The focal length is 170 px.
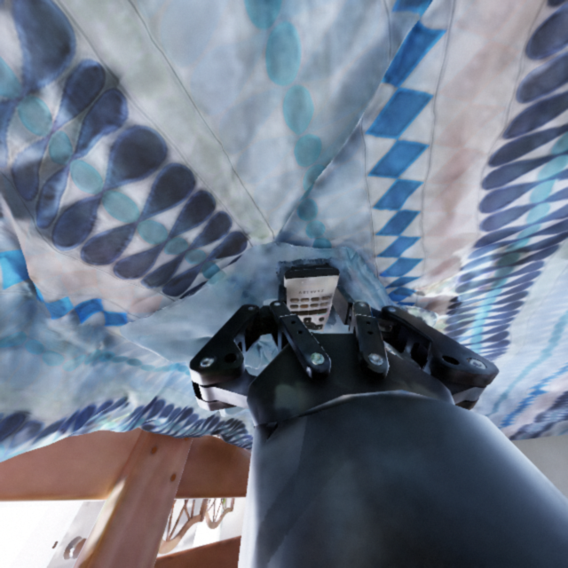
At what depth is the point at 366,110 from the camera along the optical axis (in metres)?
0.11

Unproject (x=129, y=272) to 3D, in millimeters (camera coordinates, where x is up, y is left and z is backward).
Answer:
(8, 115, -126)

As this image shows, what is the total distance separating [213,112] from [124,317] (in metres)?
0.19

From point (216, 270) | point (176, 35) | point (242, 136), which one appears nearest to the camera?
point (176, 35)

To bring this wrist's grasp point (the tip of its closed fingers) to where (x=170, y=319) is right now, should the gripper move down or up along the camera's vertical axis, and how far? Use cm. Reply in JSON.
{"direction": "down", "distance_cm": 2.3}

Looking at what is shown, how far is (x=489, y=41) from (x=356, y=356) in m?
0.18

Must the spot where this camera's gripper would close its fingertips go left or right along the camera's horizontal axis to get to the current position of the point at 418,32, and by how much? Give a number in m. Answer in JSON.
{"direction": "right", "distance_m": 0.045}

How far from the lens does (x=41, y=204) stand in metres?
0.09

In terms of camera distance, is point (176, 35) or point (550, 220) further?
point (550, 220)

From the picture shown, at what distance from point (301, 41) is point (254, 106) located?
1.23 inches

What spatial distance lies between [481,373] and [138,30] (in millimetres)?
195

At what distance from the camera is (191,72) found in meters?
0.08

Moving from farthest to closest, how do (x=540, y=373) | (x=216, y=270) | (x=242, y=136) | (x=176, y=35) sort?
1. (x=540, y=373)
2. (x=216, y=270)
3. (x=242, y=136)
4. (x=176, y=35)

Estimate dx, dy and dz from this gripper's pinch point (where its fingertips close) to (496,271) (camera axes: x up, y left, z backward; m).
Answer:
(0.024, -0.224, -0.027)

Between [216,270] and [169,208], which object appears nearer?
[169,208]

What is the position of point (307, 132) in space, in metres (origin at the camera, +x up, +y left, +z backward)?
(0.087, -0.013, -0.098)

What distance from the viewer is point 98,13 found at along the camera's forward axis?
62 mm

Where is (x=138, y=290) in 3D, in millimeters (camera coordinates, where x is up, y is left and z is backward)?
(-6, 122, -142)

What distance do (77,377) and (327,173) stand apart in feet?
1.02

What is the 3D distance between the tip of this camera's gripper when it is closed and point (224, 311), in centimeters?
8.4

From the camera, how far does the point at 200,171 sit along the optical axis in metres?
0.11

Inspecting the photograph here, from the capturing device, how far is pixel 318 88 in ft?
0.28

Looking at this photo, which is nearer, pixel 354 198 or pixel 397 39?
pixel 397 39

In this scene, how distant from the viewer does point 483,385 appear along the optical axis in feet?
0.25

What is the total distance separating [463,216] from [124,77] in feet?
0.81

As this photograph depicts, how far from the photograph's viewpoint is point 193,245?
0.14 metres

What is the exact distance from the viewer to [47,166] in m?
0.08
